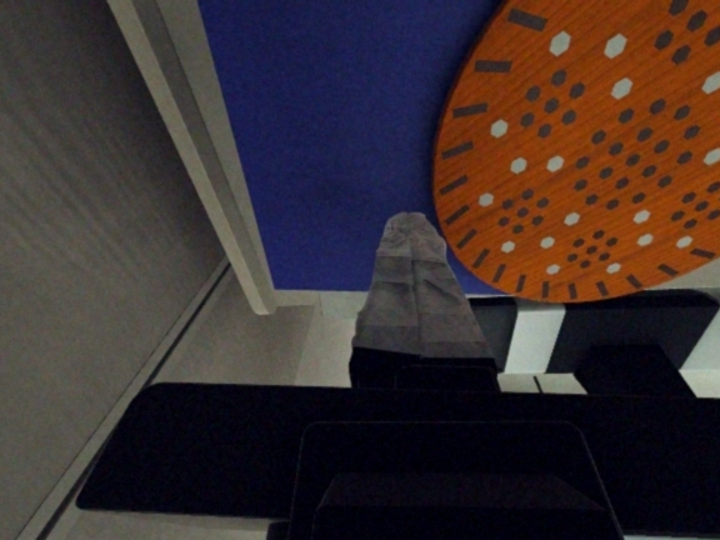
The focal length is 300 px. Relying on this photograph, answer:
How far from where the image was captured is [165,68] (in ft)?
0.703

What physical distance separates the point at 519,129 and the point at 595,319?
1.414 ft

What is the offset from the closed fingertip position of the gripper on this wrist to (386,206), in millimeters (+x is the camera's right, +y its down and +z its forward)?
(-4, -12, 33)

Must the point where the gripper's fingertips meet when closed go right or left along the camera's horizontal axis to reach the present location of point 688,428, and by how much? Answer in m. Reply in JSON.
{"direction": "right", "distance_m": 0.033}

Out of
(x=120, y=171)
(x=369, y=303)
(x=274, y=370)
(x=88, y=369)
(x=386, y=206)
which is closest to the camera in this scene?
(x=369, y=303)

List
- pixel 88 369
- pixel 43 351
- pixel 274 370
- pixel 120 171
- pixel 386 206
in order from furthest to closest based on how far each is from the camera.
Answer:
pixel 274 370 → pixel 120 171 → pixel 88 369 → pixel 43 351 → pixel 386 206

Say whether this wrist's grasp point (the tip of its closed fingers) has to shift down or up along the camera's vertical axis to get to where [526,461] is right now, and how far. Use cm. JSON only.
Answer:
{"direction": "down", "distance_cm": 4.3}

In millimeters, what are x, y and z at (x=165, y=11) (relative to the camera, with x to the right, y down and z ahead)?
(-132, -176, 212)

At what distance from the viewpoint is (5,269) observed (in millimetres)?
172

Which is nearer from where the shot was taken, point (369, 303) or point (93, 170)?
point (369, 303)

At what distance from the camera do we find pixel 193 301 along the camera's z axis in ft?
1.041

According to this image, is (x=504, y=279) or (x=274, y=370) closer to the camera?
(x=504, y=279)

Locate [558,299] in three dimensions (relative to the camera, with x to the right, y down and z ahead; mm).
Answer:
(115, 17, 172)

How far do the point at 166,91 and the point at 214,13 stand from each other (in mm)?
136

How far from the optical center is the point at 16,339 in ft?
0.574

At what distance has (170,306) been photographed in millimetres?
288

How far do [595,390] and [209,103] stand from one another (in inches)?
23.32

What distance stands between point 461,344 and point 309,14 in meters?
0.124

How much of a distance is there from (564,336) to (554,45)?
0.455 meters

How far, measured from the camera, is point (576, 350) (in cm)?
45.8

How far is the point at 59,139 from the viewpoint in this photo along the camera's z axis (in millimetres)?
202

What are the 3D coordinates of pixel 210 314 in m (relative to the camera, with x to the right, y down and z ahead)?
(-0.166, 0.050, 0.346)

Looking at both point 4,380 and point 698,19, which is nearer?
point 698,19

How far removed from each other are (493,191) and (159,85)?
0.233m

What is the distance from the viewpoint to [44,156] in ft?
0.633

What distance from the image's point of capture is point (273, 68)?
122 mm

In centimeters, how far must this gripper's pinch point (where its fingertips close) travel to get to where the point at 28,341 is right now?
22.4
